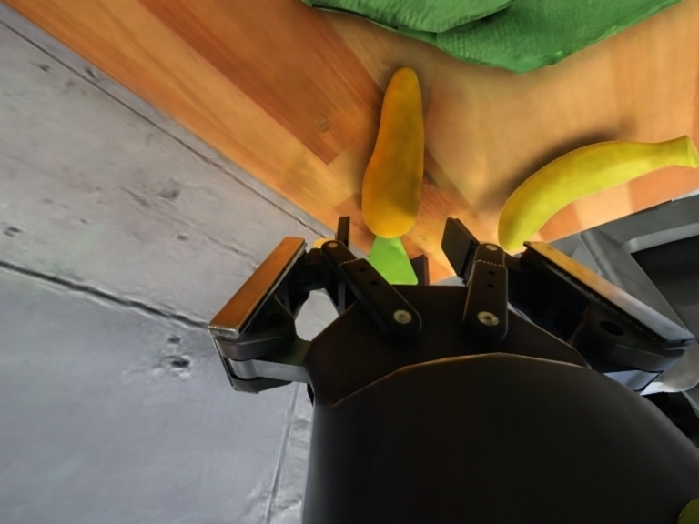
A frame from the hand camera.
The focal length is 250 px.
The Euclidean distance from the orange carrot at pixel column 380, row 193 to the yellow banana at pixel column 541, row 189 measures 0.10 meters.
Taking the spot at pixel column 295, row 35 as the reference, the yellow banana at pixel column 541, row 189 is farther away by 0.04 meters.
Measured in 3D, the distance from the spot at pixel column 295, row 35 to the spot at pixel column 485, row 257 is 0.14 meters.
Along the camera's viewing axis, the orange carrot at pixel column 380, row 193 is 0.17 meters out.
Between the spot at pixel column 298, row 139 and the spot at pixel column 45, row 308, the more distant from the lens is the spot at pixel column 298, row 139.
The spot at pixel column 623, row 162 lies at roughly 0.14 meters from the camera.
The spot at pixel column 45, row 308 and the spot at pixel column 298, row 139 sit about 0.15 meters from each other.
